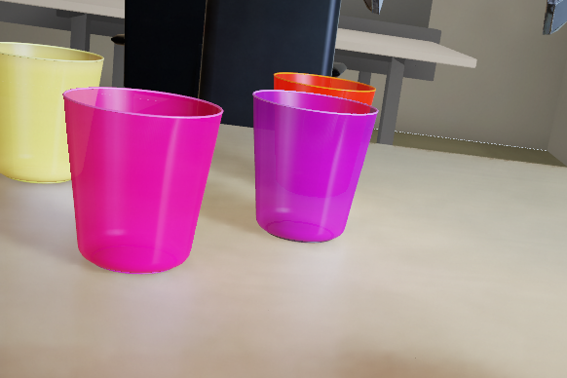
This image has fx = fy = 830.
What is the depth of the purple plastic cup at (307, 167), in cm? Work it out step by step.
Actual size ≈ 6.5 cm
Edge pixels: (254, 160), (360, 175)
Apparent size = √((360 - 254)² + (175 - 160)²) = 107 px
Distance from the camera = focal length · actual size / apparent size = 830 · 6.5 / 107 = 50.4 cm
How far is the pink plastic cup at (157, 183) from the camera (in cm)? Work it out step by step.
Actual size ≈ 6.4 cm
Edge pixels: (71, 174), (204, 189)
Apparent size = √((204 - 71)² + (189 - 174)²) = 134 px
Distance from the camera = focal length · actual size / apparent size = 830 · 6.4 / 134 = 39.6 cm
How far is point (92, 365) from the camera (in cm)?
32.1
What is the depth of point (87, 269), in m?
0.418
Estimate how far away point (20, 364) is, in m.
0.314
